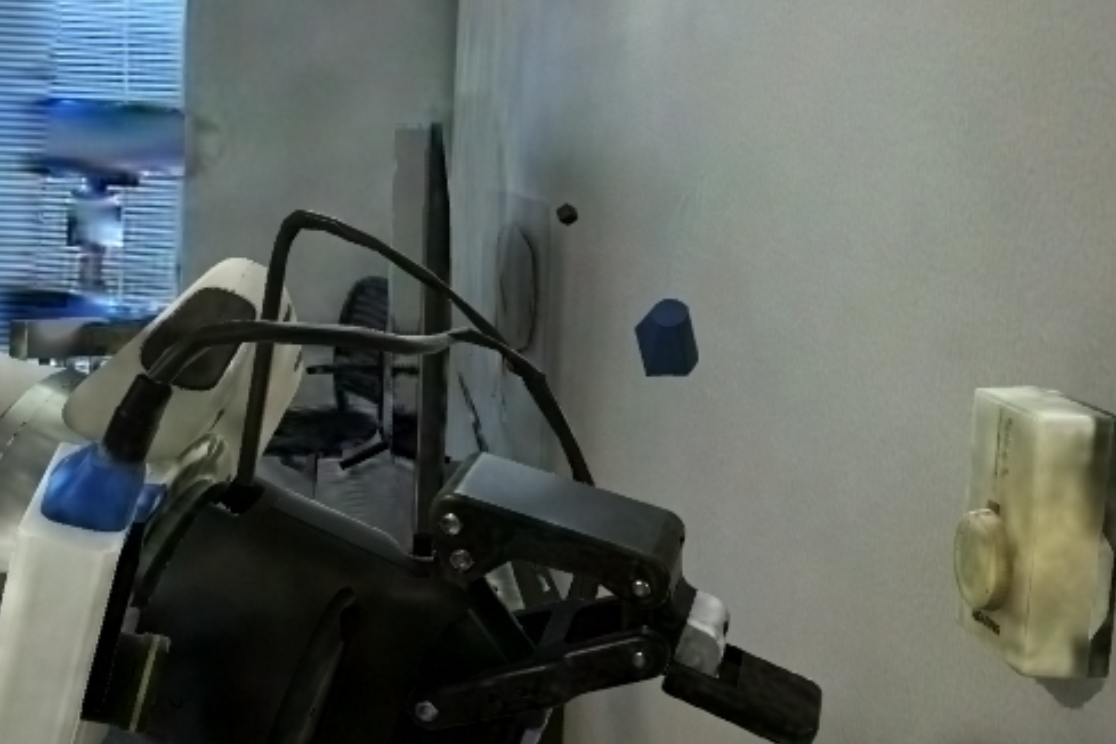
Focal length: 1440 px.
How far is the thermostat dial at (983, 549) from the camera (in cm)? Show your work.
Actual size ≈ 4.4 cm
Edges: (983, 509), (983, 611)
Size in pixels = 611 − 509 = 102 px
Distance from the camera = focal length × actual size / size in pixels = 1440 × 4.4 / 102 = 62.1 cm
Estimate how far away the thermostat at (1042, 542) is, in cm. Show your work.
Actual size ≈ 12.5 cm
Edges: (1030, 677), (1056, 390)
Size in pixels = √((1056 − 1030)² + (677 − 390)²) = 288 px
Distance from the camera = focal length × actual size / size in pixels = 1440 × 12.5 / 288 = 62.5 cm
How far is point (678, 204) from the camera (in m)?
1.411
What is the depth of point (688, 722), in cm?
132.1
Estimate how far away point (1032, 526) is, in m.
0.605
